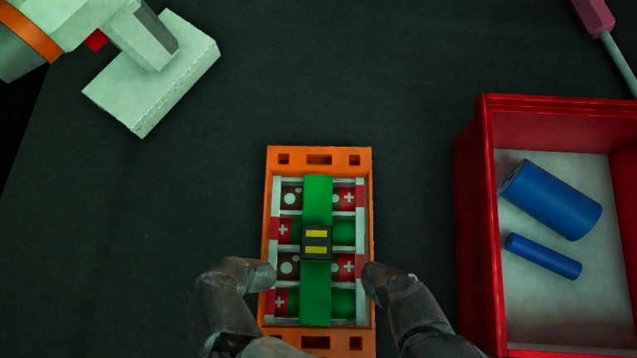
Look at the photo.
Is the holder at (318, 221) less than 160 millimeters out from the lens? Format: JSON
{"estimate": false}

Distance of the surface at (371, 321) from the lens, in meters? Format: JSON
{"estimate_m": 0.255}

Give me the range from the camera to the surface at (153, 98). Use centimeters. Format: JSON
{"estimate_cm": 31.6}

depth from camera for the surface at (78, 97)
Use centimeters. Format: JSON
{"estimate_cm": 34.0}

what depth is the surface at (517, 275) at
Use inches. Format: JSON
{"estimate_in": 11.5}

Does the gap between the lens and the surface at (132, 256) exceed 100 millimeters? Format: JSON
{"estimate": true}

